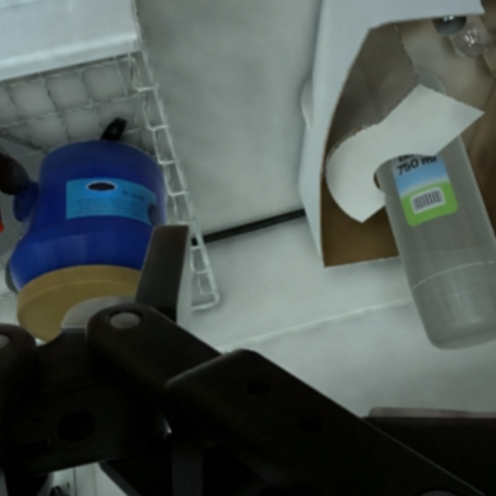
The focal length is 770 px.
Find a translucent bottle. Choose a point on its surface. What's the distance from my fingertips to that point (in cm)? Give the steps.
Where the fingertips would meet: pixel (385, 244), depth ~ 17.2 cm
Translucent bottle: pixel (452, 213), depth ~ 71.9 cm
Ahead = object depth - fingertip depth = 71.9 - 17.2 = 54.7 cm
Right of the fingertips ~ 17.3 cm
Down from the fingertips ~ -4.6 cm
Straight-line distance = sqrt(ahead**2 + right**2 + down**2) = sqrt(54.7**2 + 17.3**2 + (-4.6)**2) = 57.6 cm
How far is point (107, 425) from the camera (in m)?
0.116
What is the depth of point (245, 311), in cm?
90.2
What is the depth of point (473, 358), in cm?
82.7
